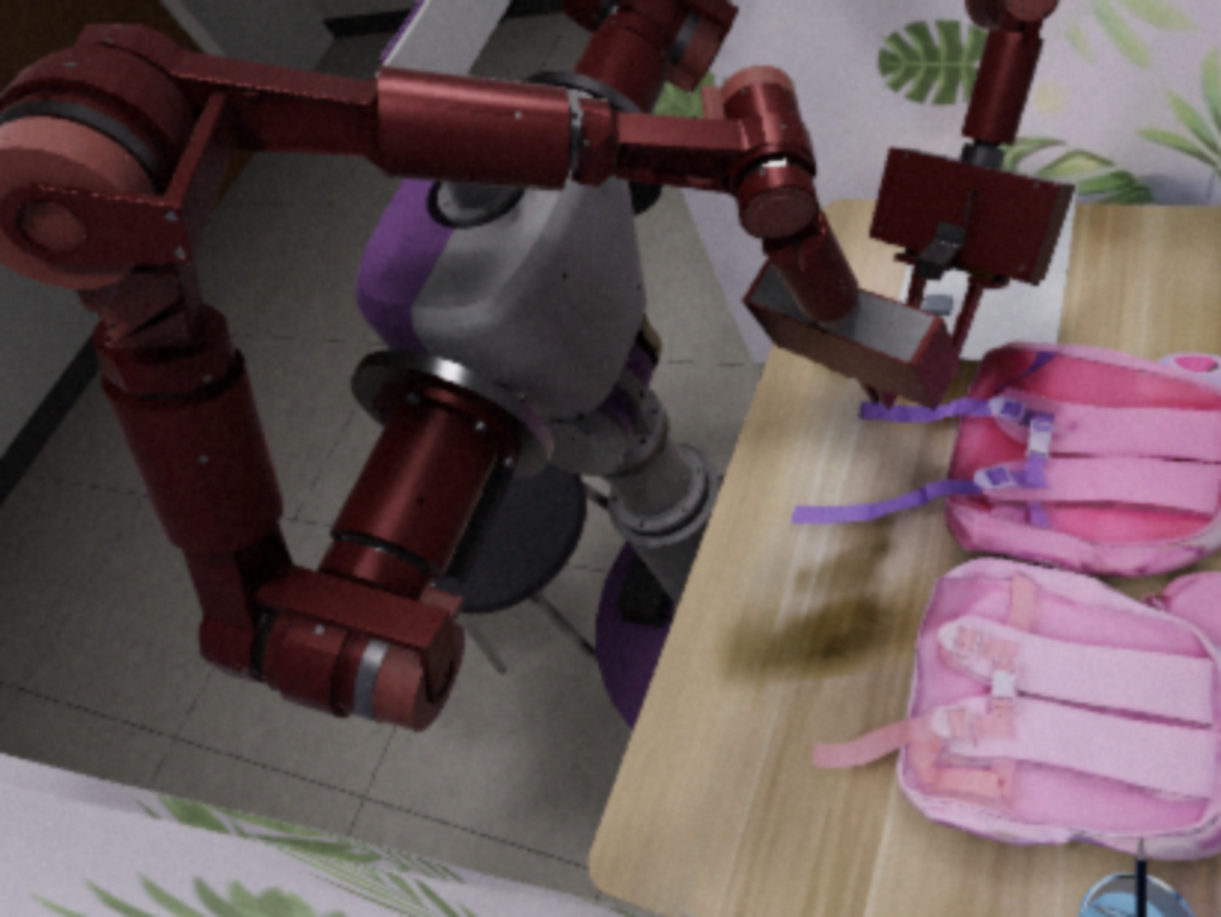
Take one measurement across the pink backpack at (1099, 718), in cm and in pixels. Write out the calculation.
Real span ~ 24.9 cm
Opposite edges: (1080, 841), (1119, 592)
Span in pixels = sqrt((1119 - 1080)**2 + (841 - 592)**2) = 252 px
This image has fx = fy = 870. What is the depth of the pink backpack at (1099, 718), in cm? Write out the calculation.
Depth = focal length * real span / span in pixels = 870 * 24.9 / 252 = 86.0 cm
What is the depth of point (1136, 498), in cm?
91.6
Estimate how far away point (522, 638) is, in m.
1.983
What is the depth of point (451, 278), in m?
0.689
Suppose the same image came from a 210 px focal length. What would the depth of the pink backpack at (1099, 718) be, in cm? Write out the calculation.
Depth = focal length * real span / span in pixels = 210 * 24.9 / 252 = 20.8 cm
